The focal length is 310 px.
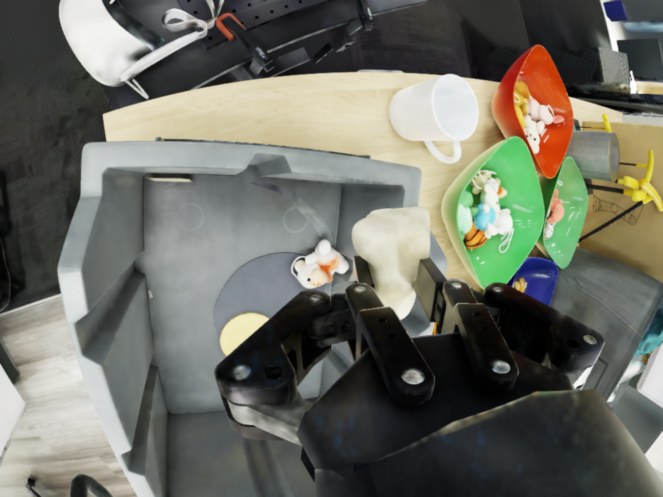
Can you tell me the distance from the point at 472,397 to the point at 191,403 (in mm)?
386

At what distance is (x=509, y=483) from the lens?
0.089 feet

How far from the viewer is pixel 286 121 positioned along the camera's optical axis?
321 millimetres

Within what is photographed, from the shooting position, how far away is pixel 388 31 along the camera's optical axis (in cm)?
121.4

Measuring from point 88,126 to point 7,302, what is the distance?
816 millimetres

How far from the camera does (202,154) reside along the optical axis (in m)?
0.187

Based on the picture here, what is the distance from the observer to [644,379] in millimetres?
549

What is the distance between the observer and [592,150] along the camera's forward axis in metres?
0.421

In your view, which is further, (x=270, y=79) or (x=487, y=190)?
(x=487, y=190)

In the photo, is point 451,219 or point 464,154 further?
point 464,154

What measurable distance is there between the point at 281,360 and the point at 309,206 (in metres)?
0.270

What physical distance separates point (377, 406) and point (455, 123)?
14.58 inches

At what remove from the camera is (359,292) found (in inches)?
4.82

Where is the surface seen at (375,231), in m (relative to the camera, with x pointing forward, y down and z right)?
(0.143, -0.008, 0.021)

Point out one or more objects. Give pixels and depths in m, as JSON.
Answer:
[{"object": "white mug", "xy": [418, 103], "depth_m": 0.308}]

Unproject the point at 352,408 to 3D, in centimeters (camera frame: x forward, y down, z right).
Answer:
(7.1, 4.0, 0.5)

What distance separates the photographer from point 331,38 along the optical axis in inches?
19.63

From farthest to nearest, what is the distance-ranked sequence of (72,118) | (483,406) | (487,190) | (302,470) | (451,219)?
(72,118) > (487,190) > (451,219) > (302,470) > (483,406)
